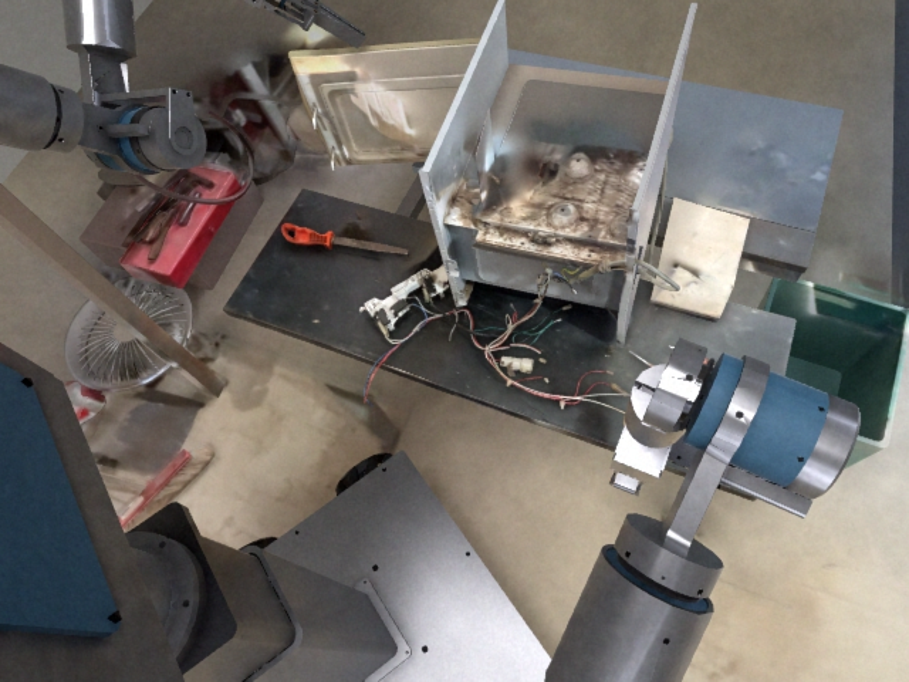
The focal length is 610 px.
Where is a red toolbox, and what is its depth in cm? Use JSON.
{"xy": [161, 246], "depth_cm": 187.7}
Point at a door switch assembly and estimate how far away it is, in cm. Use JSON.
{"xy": [384, 314], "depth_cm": 97.8}
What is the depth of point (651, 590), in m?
0.357
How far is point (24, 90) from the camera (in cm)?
56.1
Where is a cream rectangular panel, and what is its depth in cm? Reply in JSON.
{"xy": [696, 233], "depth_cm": 99.2}
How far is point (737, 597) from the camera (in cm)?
145.3
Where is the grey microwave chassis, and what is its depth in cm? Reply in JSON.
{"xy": [604, 154], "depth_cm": 83.1}
